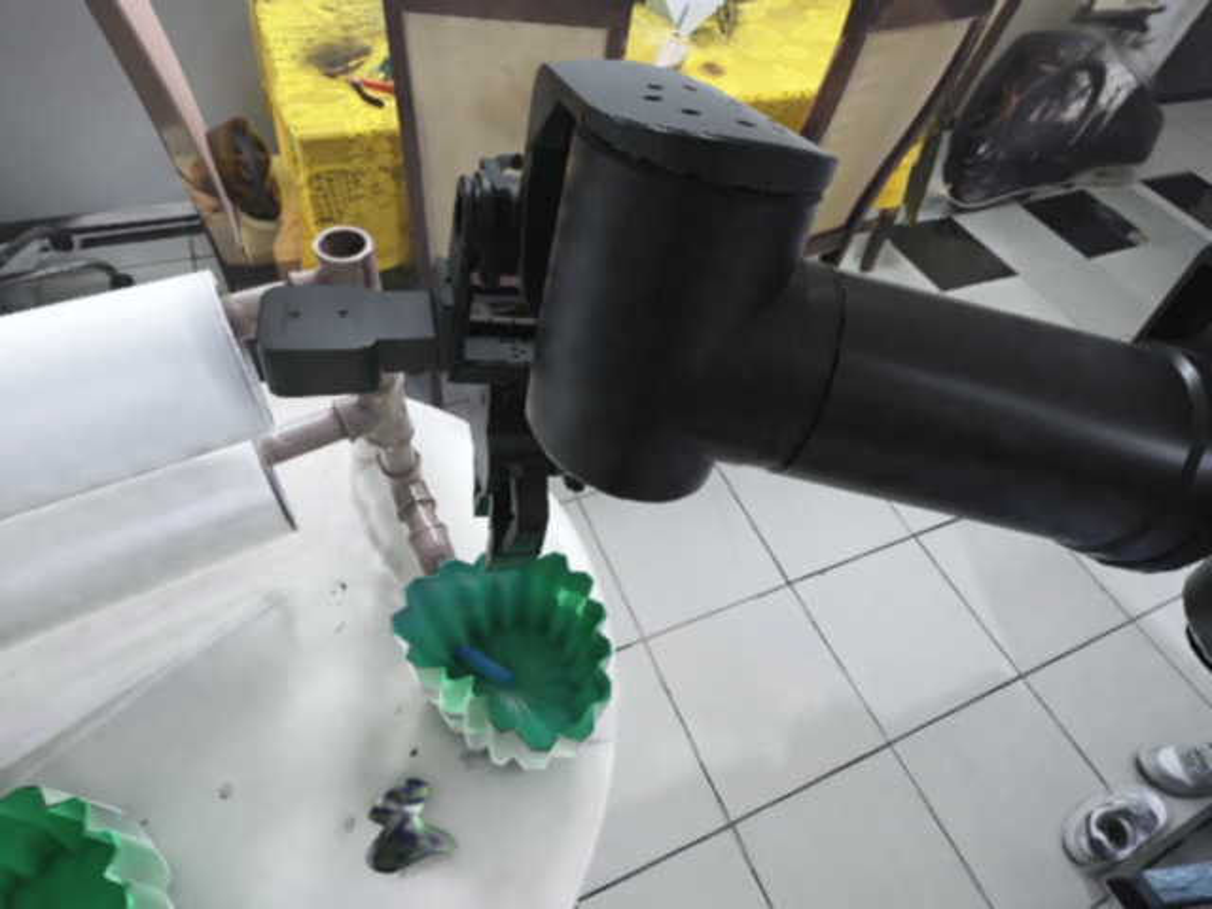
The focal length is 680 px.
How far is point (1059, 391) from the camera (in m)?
0.210
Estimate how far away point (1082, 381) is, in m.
0.211
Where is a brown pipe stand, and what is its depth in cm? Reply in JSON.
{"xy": [370, 417], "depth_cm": 47.9}
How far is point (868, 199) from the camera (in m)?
1.726
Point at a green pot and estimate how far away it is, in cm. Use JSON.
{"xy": [487, 642], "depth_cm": 53.4}
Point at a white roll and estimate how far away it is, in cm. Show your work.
Pixel: (161, 404)
Endpoints: (82, 299), (139, 475)
Size in pixels = sqrt((139 - 82)^2 + (475 - 299)^2) = 185 px
Physical size ≈ 9.4 cm
Distance = focal length * physical size / size in pixels = 680 * 9.4 / 185 = 34.6 cm
